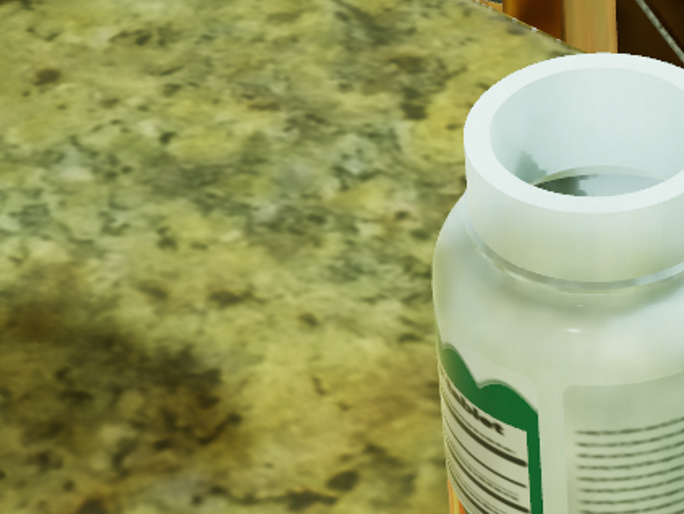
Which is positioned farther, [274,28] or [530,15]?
[530,15]

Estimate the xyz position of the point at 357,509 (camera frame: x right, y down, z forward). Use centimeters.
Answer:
(0.3, 4.4, 49.8)

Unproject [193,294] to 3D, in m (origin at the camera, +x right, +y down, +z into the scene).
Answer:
(-0.029, 0.007, 0.548)

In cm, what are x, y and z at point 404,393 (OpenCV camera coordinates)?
(1.1, 2.5, 52.1)

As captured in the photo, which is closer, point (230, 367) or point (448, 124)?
point (230, 367)

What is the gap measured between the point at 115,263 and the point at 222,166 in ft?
0.117

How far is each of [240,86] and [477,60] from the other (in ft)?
0.165

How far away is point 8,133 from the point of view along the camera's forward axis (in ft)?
1.950

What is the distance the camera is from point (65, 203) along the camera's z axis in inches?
22.60

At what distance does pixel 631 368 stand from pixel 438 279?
0.111 ft

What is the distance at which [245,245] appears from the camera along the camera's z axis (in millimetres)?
559

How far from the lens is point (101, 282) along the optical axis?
0.553 m

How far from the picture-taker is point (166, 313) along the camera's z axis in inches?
21.44

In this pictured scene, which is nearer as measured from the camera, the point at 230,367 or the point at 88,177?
the point at 230,367

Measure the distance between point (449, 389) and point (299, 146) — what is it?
0.163 m

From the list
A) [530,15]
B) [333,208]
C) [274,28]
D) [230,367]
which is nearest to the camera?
[230,367]

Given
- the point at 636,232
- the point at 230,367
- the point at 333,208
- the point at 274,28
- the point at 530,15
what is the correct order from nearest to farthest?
1. the point at 636,232
2. the point at 230,367
3. the point at 333,208
4. the point at 274,28
5. the point at 530,15

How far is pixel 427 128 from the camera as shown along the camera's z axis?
0.584 m

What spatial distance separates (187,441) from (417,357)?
1.82 inches

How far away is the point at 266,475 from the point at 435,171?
9.2 centimetres

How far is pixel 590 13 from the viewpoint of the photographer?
1.230 m

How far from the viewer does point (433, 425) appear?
20.23 inches

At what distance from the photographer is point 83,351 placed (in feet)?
1.765
